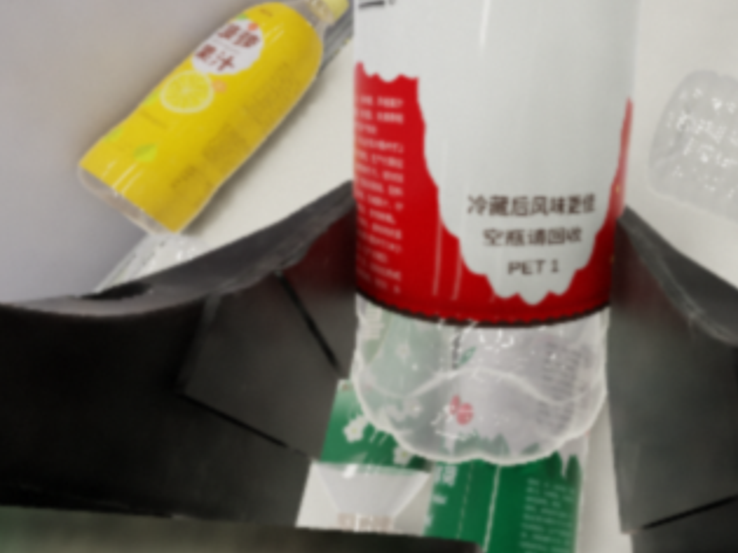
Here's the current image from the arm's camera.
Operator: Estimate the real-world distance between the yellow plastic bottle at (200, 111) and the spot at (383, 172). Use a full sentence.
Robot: The distance separating the yellow plastic bottle at (200, 111) and the spot at (383, 172) is roughly 304 mm.
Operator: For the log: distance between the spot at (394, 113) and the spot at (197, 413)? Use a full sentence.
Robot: Measured point to point, the spot at (394, 113) and the spot at (197, 413) are 61 mm apart.
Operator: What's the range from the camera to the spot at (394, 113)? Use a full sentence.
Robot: Relative to the camera, the spot at (394, 113) sits at a depth of 112 mm.
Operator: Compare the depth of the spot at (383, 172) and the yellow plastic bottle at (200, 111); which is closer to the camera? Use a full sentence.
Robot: Depth-wise, of the spot at (383, 172) and the yellow plastic bottle at (200, 111), the nearer is the spot at (383, 172).
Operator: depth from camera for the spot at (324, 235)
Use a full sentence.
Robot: From the lens, the spot at (324, 235) is about 114 mm away.
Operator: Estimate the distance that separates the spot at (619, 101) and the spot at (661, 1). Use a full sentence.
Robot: Taking depth into account, the spot at (619, 101) and the spot at (661, 1) are 324 mm apart.
